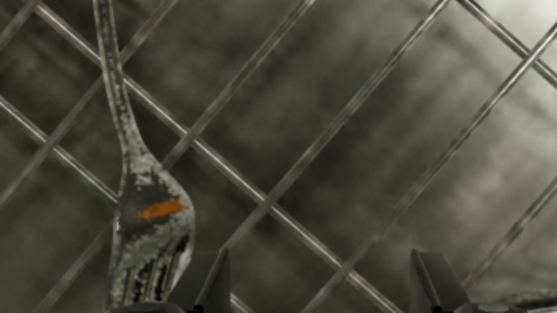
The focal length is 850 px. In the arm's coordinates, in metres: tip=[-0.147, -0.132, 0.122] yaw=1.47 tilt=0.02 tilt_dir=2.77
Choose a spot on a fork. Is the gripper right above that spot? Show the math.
Fork: at (162, 225)
Where the gripper would land: (316, 214)
Error right in the picture ~ -0.039 m
Error up in the picture ~ 0.005 m
Picture right, in the arm's axes = (cos(yaw), sin(yaw)) = (cos(1.47), sin(1.47)) = (0.101, 0.995)
Picture up, in the arm's axes = (-sin(yaw), cos(yaw)) = (-0.995, 0.101)
Move = error right * picture right + error up * picture up = -0.039 * (0.101, 0.995) + 0.005 * (-0.995, 0.101) = (-0.009, -0.038) m
Target = tip + move = (-0.147, -0.132) + (-0.009, -0.038) = (-0.156, -0.170) m
Distance to move = sqrt((-0.009)**2 + (-0.038)**2) = 0.039 m
Lined up (within 0.02 m)? 0.039 >= 0.02, so no
